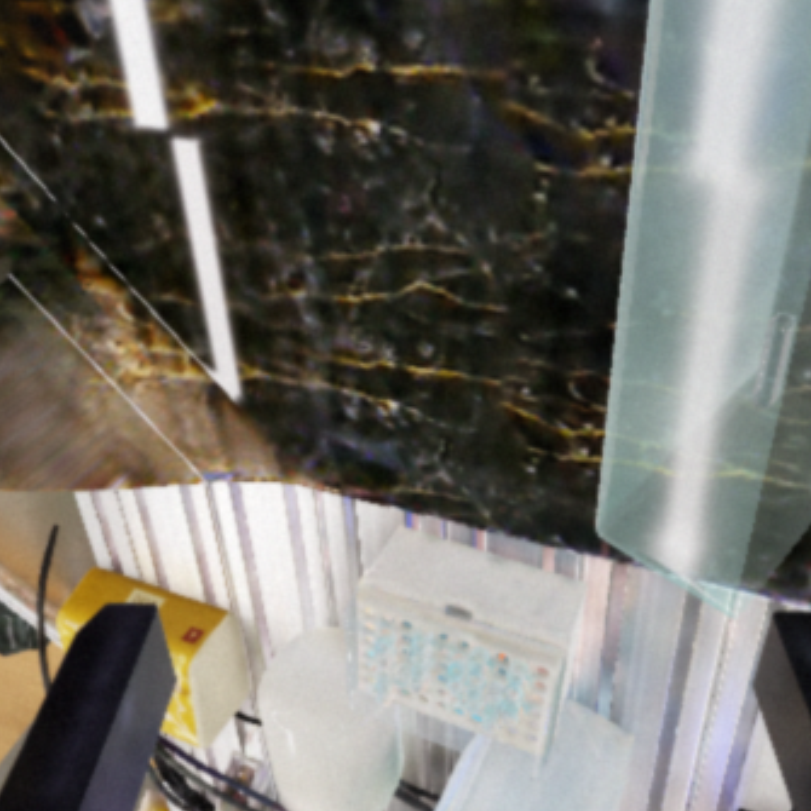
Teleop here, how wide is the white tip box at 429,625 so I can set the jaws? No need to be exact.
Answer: Roughly 12 centimeters.
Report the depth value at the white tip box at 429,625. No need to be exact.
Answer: Roughly 45 centimeters.
